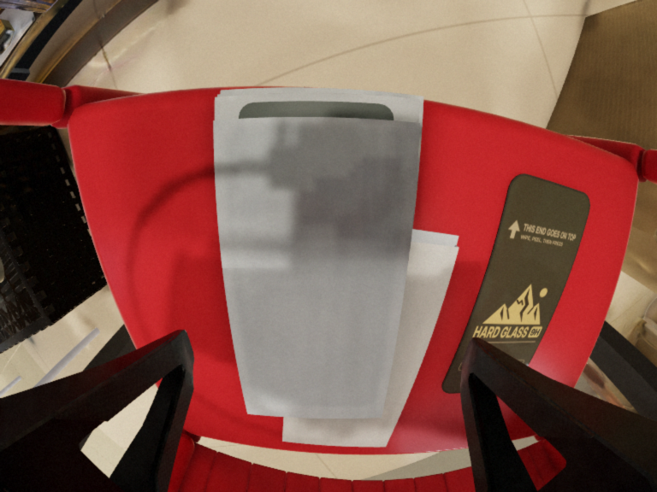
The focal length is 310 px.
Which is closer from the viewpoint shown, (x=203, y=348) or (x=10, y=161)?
(x=203, y=348)

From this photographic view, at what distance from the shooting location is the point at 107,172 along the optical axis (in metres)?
0.13

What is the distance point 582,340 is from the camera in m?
0.17

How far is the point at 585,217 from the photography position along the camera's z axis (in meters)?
0.14

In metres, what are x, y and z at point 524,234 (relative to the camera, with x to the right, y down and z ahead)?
(0.106, -0.006, 0.144)

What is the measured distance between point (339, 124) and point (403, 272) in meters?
0.07

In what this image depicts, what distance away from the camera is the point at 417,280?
149 millimetres

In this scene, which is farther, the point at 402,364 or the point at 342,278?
the point at 402,364

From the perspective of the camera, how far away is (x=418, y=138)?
116 mm

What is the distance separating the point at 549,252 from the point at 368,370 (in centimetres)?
12.5

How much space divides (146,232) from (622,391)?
531 millimetres

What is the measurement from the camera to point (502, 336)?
0.549 feet

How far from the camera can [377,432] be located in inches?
7.54

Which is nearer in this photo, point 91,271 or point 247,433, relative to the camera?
point 247,433

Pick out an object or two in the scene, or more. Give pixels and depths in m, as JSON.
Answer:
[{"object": "dark screen protector", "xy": [504, 295], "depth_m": 0.157}]

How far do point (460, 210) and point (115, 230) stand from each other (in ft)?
0.60

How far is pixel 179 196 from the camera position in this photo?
0.14 m

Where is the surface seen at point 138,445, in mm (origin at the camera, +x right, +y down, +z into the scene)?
(-59, 61, 68)
